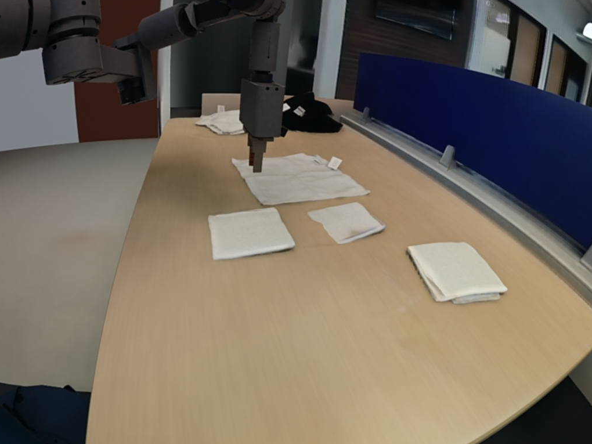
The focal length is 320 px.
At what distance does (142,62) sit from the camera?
501mm

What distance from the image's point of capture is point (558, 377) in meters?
0.330

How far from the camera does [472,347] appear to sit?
391mm

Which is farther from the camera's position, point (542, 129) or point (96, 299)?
point (96, 299)

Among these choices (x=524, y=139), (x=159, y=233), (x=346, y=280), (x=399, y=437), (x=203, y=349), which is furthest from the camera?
(x=524, y=139)

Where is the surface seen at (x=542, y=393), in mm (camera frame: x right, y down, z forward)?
(359, 242, 309)

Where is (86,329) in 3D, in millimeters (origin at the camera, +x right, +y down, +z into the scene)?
(-870, 461, 1070)

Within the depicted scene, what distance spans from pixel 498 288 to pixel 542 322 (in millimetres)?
117

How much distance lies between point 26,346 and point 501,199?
1800 millimetres

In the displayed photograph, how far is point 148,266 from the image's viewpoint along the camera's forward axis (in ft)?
1.521

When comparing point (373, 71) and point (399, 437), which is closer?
point (399, 437)

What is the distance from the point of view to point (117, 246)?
1596 mm

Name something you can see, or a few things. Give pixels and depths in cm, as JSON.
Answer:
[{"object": "black towel", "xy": [303, 116], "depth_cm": 134.5}, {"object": "folded towel", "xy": [249, 227], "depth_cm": 59.0}, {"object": "white towel", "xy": [312, 174], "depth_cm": 88.9}]

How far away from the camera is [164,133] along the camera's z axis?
1.135 metres

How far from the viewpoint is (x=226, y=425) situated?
0.269 meters

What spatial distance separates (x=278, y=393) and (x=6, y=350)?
1.333 meters

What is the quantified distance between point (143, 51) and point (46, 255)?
1.536m

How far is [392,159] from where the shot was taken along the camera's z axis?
1.155 meters
